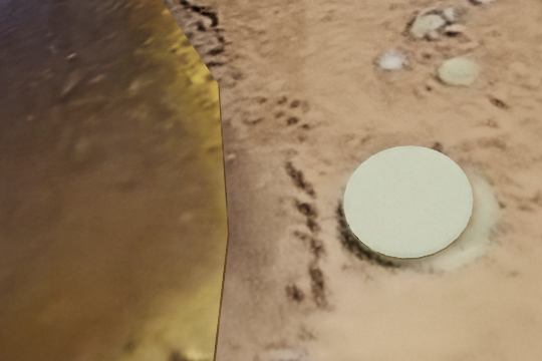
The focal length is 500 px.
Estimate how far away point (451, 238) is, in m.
0.127
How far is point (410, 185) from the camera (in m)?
0.138
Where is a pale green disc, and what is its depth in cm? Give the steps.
Location: (390, 203)
Edge pixels: (344, 202), (472, 202)
Size in pixels = 472 - 344 = 128 px
Actual size ~ 3.4 cm
Depth = focal length * actual size / size in pixels = 500 * 3.4 / 128 = 13.3 cm
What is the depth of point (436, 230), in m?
0.129
